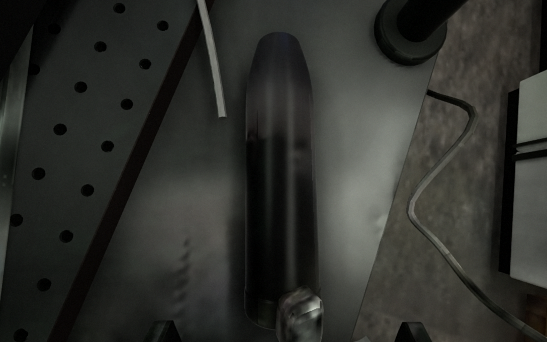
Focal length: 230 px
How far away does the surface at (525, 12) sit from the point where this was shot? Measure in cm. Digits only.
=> 112.1
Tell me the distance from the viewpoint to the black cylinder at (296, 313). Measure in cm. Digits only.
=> 8.4
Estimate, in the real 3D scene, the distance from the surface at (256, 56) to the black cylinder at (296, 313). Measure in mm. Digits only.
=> 124
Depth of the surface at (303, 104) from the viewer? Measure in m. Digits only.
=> 0.115
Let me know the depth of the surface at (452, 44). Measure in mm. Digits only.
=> 1075
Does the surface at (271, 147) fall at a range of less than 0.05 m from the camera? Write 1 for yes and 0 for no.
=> 0
